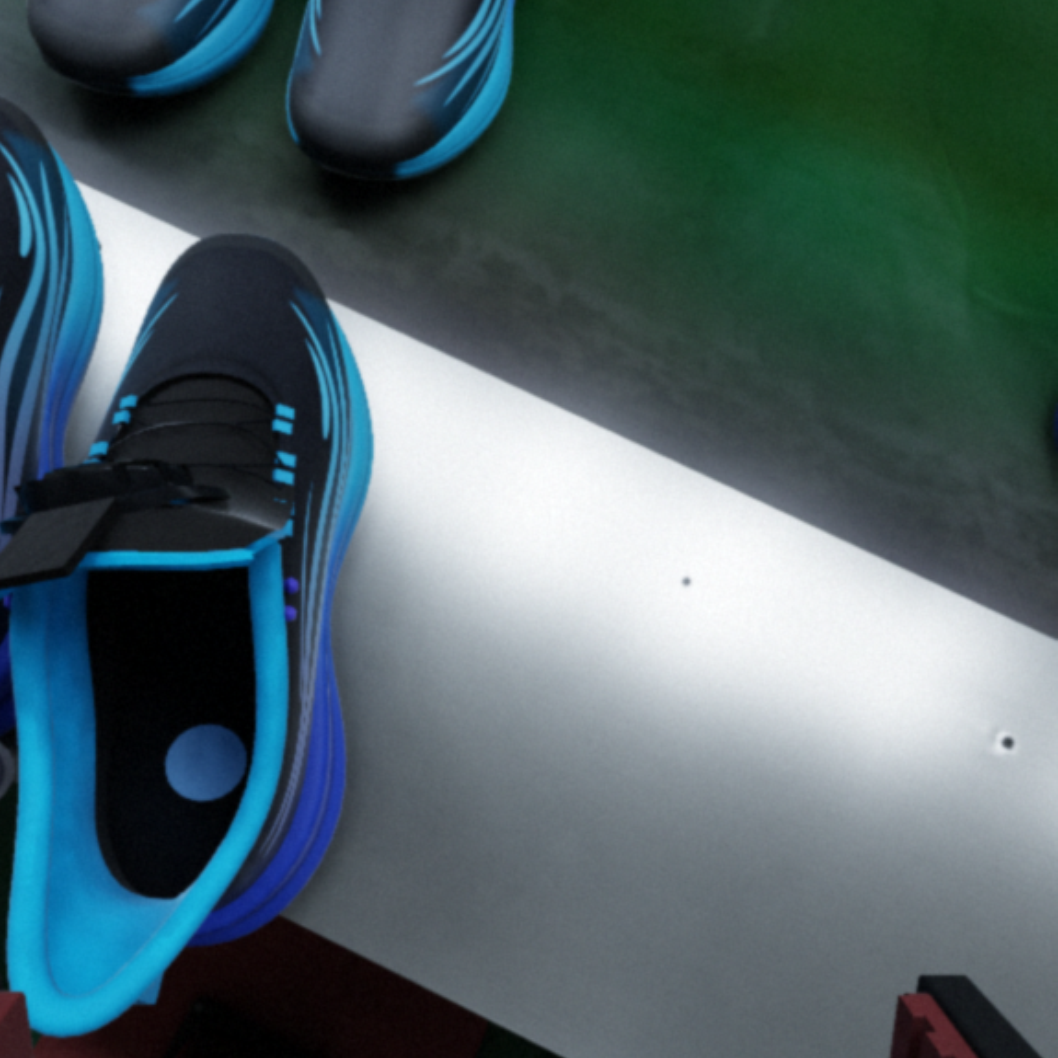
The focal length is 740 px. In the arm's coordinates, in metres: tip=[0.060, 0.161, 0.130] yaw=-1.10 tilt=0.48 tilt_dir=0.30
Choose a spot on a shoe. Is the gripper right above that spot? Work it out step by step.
Shoe: at (223, 416)
Going straight down, the gripper lands at: (418, 809)
Offset right in the image ≈ -0.069 m
Offset up in the image ≈ 0.129 m
Image right, in the arm's axes = (cos(yaw), sin(yaw)) = (cos(-1.10), sin(-1.10)) = (0.454, -0.891)
Image up, in the arm's axes = (-sin(yaw), cos(yaw)) = (0.891, 0.454)
Move = offset right * image right + offset up * image up = -0.069 * (0.454, -0.891) + 0.129 * (0.891, 0.454) = (0.084, 0.120) m
Target = tip + move = (0.060, 0.161) + (0.084, 0.120) = (0.144, 0.281) m
Length of the move = sqrt(0.084^2 + 0.120^2) = 0.146 m
Lined up (within 0.02 m)? 0.146 >= 0.02, so no
